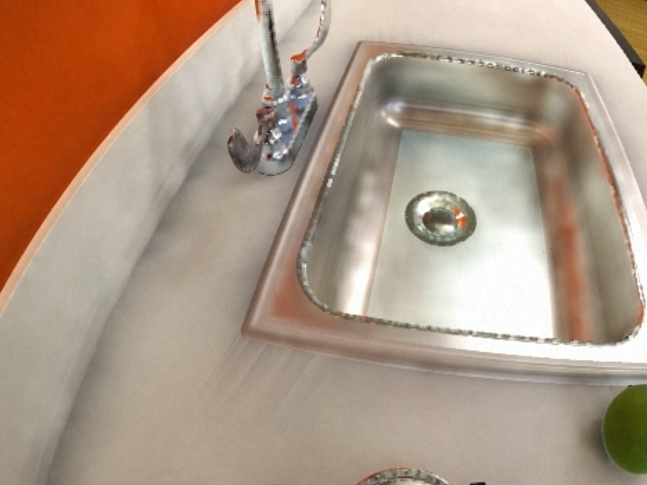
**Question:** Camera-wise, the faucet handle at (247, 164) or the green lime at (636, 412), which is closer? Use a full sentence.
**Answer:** Looking at the faucet handle at (247, 164) and the green lime at (636, 412), the camera sits closer to the green lime.

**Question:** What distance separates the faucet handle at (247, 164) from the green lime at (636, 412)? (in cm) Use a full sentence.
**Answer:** Between the faucet handle at (247, 164) and the green lime at (636, 412), the distance is 31.8 cm.

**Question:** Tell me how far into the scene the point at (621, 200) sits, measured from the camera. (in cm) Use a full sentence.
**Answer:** Along the camera's viewing axis, the point at (621, 200) is 34.2 cm out.

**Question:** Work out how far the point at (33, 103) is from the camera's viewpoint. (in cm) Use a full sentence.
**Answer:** From the lens, the point at (33, 103) is about 22.2 cm away.

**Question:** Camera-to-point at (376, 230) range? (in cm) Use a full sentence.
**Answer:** From where the picture was taken, the point at (376, 230) is about 48.8 cm away.

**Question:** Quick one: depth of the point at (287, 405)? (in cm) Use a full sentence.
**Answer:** The range from the camera to the point at (287, 405) is 26.8 cm.

